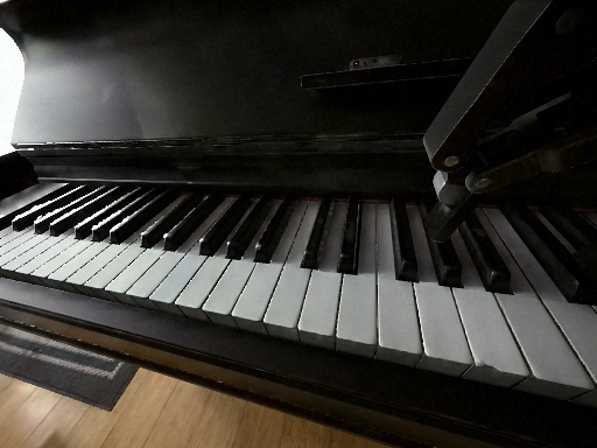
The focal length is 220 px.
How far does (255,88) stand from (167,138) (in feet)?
0.382

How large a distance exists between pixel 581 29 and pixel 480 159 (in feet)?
0.150

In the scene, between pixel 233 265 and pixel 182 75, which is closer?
pixel 233 265

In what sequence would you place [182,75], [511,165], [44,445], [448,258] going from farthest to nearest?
[44,445], [182,75], [448,258], [511,165]

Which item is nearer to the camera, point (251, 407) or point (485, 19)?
point (485, 19)

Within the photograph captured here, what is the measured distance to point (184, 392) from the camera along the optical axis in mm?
767

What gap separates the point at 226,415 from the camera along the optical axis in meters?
0.705

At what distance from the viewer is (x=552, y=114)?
0.320 feet

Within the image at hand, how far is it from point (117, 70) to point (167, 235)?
24.6 cm

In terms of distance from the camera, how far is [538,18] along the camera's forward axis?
0.213 feet

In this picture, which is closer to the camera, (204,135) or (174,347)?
(174,347)

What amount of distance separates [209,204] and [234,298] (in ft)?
0.433

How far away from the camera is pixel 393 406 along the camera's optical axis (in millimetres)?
120

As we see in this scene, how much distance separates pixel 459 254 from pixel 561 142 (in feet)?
0.337

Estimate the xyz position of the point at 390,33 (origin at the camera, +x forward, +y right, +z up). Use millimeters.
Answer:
(195, 81, 170)

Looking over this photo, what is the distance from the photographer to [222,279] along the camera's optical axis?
17.4 cm

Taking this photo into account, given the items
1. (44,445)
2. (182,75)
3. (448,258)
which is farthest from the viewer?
(44,445)

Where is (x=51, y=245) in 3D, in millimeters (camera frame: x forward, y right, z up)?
(238, -267, -23)

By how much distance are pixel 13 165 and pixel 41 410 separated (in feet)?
3.281

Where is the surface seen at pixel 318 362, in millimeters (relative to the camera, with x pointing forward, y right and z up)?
(138, 13, -87)

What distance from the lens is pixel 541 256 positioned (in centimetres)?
15.5

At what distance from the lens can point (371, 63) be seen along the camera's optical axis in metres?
0.195

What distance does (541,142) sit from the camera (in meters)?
0.087
